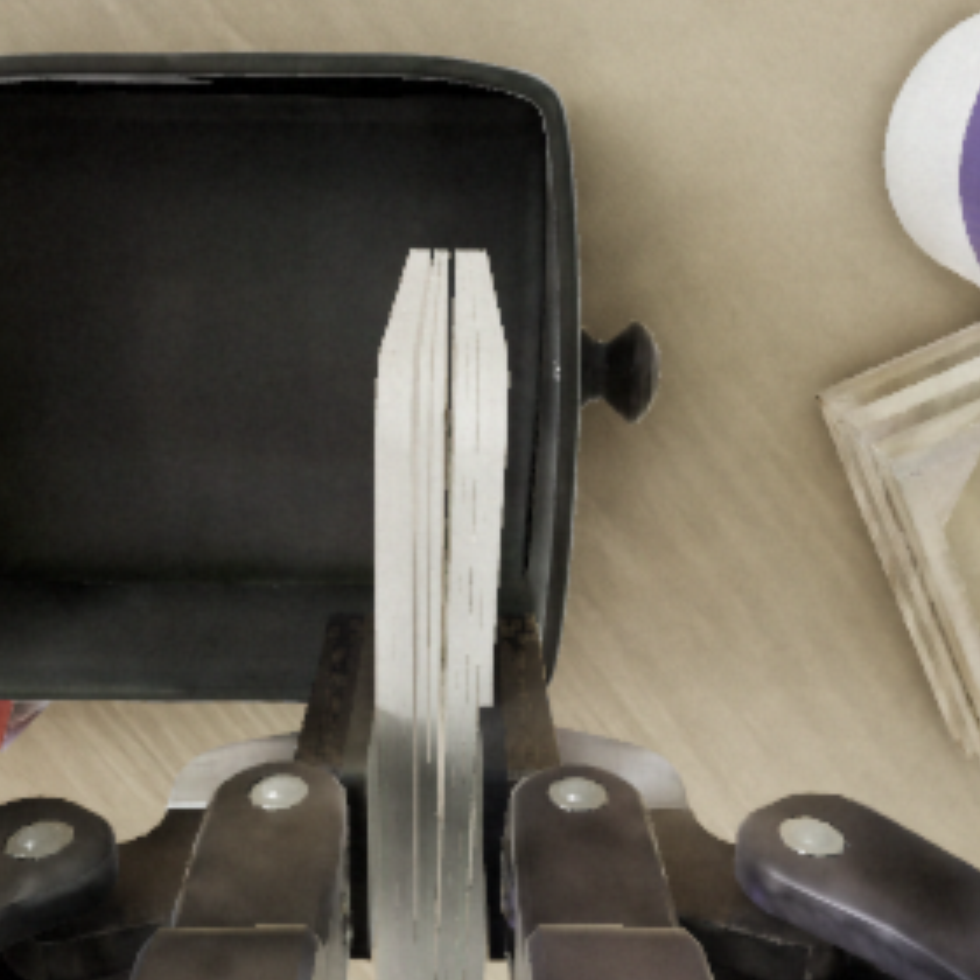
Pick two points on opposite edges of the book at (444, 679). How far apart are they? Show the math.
Physical span ≈ 1.2 cm
Edge pixels: (375, 679), (493, 679)
Span in the image = 493 − 375 = 118 px
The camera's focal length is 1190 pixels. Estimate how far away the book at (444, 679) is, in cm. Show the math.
Depth = focal length × physical span ÷ span in the image = 1190 × 1.2 ÷ 118 = 12.1 cm
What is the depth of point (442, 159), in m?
0.285
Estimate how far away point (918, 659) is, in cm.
33.3
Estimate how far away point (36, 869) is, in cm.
9.2
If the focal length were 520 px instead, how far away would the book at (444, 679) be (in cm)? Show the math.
Depth = focal length × physical span ÷ span in the image = 520 × 1.2 ÷ 118 = 5.3 cm
